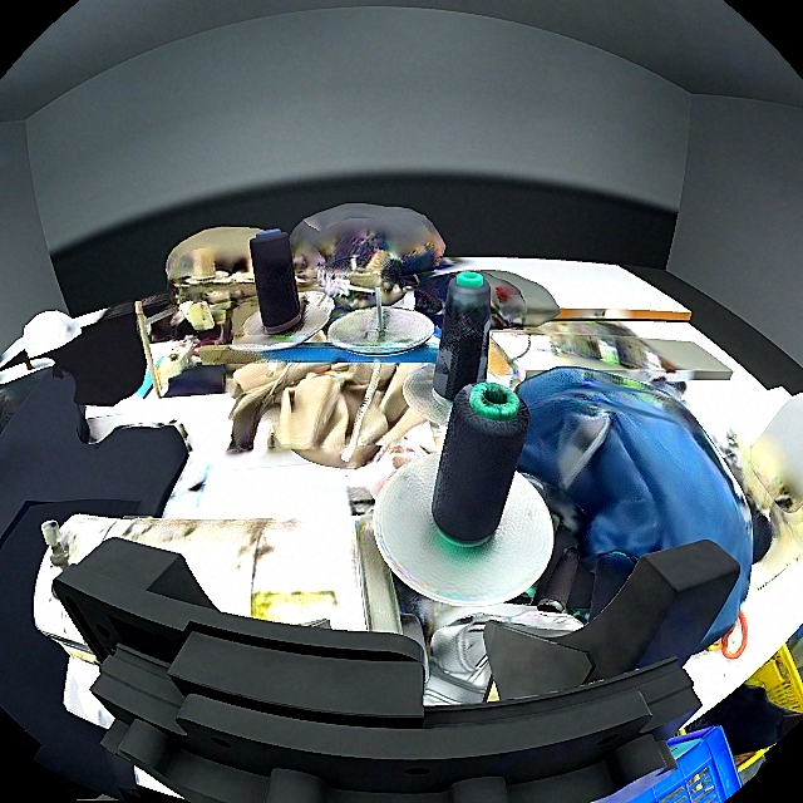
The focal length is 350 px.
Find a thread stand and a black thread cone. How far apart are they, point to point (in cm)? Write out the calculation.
Thread stand: at (496, 558), depth ≈ 20.5 cm
Black thread cone: at (493, 422), depth ≈ 16.0 cm
Gap across the image ≈ 9.2 cm
Depth gap = 20.5 − 16.0 = 4.5 cm
Straight-line distance = √(gap across the image² + depth gap²) = √(9.2² + 4.5²) = 10.2 cm
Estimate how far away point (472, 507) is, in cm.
18.2
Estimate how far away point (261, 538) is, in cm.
21.8
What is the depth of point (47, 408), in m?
0.566
